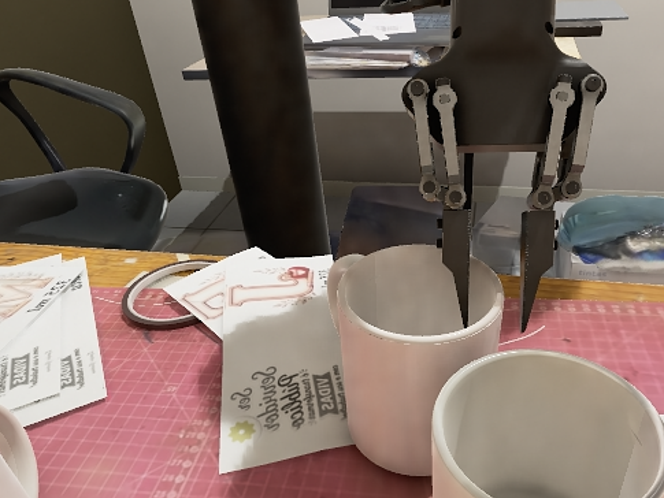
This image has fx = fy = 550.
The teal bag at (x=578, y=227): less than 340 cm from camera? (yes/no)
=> Yes.
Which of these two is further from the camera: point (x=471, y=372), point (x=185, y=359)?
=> Point (x=185, y=359).
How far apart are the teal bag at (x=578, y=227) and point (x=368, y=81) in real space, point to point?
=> 100.2 cm.
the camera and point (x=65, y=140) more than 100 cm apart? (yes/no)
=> Yes.
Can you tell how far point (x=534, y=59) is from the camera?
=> 25.1 cm.
